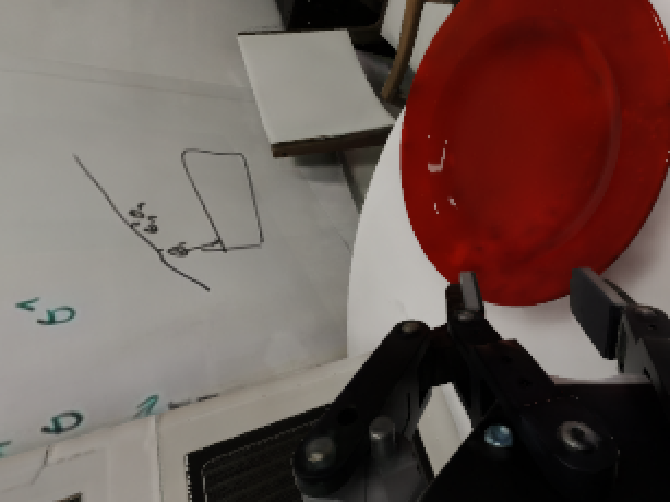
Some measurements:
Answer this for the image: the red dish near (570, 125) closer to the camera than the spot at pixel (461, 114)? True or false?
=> true
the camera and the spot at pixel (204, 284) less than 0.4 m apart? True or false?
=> false
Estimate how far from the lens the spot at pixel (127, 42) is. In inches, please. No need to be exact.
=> 39 in
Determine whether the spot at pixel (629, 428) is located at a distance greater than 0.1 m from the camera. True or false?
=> false
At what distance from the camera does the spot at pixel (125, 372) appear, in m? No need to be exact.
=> 0.64 m
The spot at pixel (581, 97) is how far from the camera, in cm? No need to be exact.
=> 22 cm
